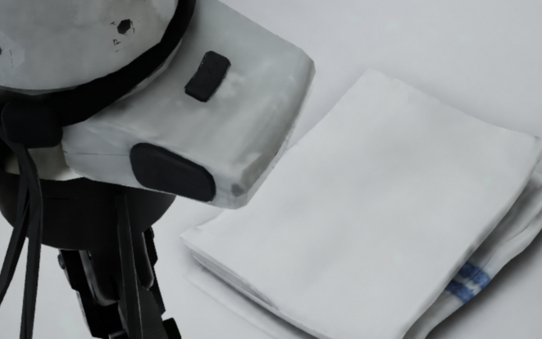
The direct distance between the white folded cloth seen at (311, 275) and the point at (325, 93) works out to 0.154 m.
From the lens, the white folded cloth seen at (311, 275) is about 0.993 m away.
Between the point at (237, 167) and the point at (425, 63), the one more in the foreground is the point at (237, 167).
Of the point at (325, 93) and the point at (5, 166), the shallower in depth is the point at (5, 166).
